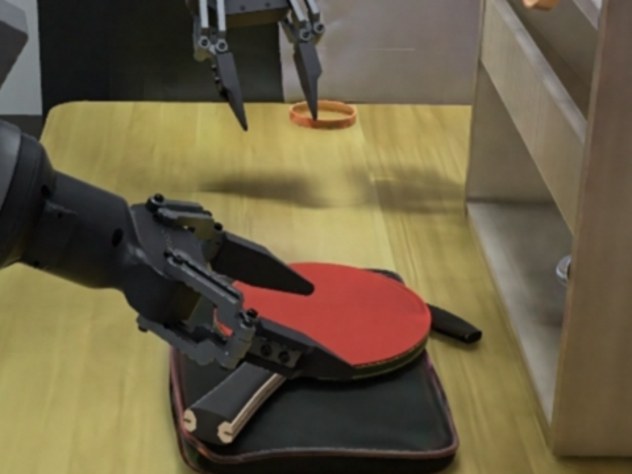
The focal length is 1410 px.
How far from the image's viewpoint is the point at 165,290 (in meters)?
0.67

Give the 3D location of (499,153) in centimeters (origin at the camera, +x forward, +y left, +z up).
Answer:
(125.4, -16.2, 7.4)

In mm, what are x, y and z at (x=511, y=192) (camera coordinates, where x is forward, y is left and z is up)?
(1270, -174, 39)

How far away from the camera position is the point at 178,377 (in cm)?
94.8

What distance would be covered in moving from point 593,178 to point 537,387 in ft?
0.63

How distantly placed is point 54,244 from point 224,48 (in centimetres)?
42.1

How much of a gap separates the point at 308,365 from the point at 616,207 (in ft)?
0.83

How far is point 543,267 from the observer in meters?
1.15

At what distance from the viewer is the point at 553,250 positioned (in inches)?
46.64

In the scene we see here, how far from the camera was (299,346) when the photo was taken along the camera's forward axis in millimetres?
685

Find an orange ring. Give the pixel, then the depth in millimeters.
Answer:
[333,104], 1528 millimeters

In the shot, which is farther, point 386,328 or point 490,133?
point 490,133

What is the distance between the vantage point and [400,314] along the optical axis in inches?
40.41

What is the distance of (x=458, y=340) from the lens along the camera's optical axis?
105.3 centimetres

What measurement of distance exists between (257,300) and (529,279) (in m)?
0.24

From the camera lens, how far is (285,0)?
1087 millimetres

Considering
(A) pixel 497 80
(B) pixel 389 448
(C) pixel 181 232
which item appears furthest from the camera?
(A) pixel 497 80

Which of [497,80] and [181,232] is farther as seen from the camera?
[497,80]
